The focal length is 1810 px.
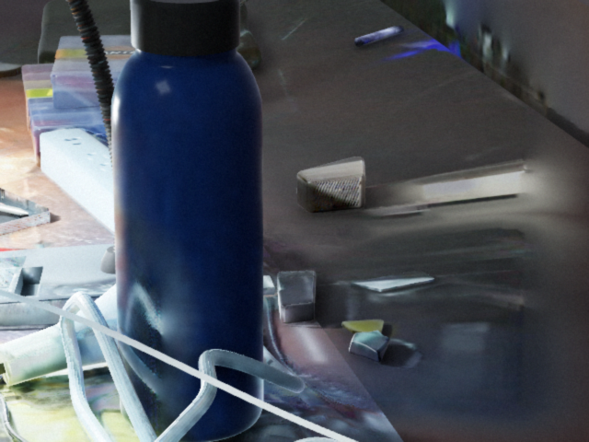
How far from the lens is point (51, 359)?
1.109 meters

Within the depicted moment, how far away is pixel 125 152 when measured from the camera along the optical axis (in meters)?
0.994

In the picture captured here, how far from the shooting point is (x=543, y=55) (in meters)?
1.751

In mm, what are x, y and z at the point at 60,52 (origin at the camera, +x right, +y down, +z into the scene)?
(-211, -151, 1634)

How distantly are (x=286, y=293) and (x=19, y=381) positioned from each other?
0.686ft

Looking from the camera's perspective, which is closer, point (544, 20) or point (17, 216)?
point (17, 216)

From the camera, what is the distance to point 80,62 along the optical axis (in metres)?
1.604

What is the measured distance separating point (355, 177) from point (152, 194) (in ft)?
1.494

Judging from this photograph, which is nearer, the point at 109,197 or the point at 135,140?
the point at 135,140

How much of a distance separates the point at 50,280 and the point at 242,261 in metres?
0.264

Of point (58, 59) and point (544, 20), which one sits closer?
point (58, 59)

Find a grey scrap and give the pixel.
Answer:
(367, 345)

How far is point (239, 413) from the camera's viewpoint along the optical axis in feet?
3.422

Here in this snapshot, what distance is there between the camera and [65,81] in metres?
1.563

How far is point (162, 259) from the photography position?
3.282 ft

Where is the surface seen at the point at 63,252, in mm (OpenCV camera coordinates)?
(-165, 23, 1293)

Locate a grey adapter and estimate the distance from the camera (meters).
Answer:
(295, 284), 1.246 meters

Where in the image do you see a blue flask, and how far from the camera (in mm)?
(167, 299), 1007 mm

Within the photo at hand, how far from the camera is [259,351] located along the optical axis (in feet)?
3.445

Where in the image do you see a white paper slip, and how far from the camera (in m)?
(377, 285), 1.275 m

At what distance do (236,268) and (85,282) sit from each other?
0.247 m

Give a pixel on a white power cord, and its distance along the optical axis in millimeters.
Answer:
(171,433), 959 millimeters
